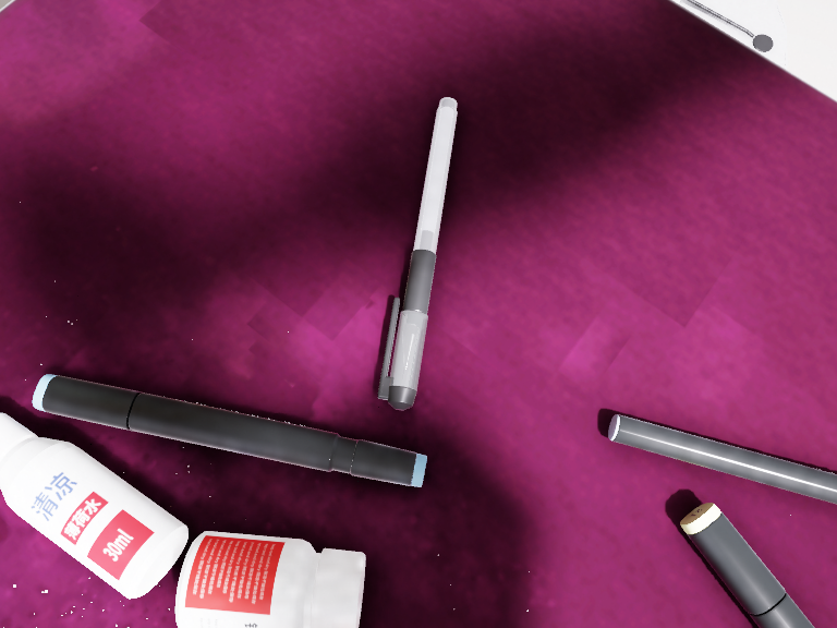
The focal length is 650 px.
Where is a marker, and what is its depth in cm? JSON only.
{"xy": [719, 551], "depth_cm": 23.1}
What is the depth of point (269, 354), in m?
0.263
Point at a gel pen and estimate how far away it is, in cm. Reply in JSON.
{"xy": [439, 177], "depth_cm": 27.8}
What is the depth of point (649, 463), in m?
0.253
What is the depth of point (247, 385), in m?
0.259
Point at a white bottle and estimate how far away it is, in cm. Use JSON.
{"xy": [39, 495], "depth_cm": 21.7}
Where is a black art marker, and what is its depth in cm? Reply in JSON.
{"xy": [179, 419], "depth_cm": 23.9}
